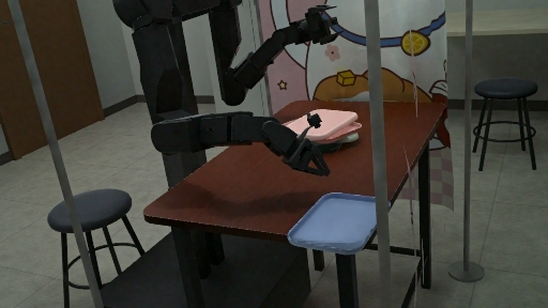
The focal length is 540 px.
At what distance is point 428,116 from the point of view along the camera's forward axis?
1.81m

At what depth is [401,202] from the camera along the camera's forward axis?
2836 mm

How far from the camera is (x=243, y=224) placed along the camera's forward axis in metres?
1.26

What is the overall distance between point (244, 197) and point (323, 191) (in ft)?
0.66

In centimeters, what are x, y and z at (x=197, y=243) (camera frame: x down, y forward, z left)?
(30.9, 187.8, 26.4)

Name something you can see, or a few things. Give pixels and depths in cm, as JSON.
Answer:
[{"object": "stool", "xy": [103, 209], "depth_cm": 208.3}, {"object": "blue tray", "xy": [348, 230], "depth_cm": 116.8}]

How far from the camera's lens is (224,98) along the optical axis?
6.346 ft

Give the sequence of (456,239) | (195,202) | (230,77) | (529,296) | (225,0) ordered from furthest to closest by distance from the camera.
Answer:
(456,239) > (529,296) > (230,77) > (225,0) > (195,202)

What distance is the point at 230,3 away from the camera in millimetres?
1747

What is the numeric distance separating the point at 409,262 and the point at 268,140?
1.31 m

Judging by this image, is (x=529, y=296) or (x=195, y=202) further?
(x=529, y=296)

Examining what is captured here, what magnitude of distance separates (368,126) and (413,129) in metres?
0.15

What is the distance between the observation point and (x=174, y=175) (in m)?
1.81

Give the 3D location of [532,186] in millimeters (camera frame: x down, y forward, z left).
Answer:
(170, 2831, -1346)

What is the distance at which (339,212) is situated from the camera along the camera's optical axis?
1.25 metres

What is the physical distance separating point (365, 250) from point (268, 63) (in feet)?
3.42

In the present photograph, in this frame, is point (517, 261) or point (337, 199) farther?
point (517, 261)

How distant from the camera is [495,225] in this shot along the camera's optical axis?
252.3cm
